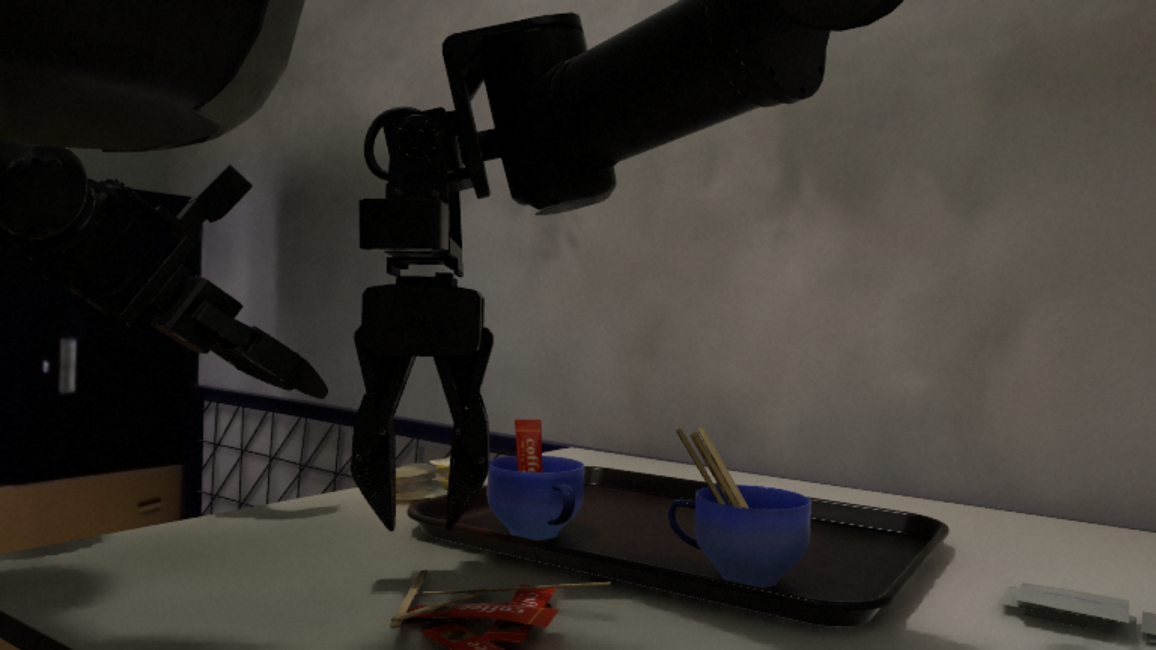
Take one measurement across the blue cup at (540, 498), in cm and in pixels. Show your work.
True span ≈ 8.2 cm
Edge pixels: (487, 498), (583, 498)
Span in the image = 583 - 487 = 96 px
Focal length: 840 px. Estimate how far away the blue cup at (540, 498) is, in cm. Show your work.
Distance from the camera = focal length * true span / span in the image = 840 * 8.2 / 96 = 71.7 cm
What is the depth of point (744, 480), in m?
1.035
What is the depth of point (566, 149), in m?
0.549
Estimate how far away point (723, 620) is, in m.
0.551
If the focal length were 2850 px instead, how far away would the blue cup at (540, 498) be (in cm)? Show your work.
Distance from the camera = focal length * true span / span in the image = 2850 * 8.2 / 96 = 243.4 cm
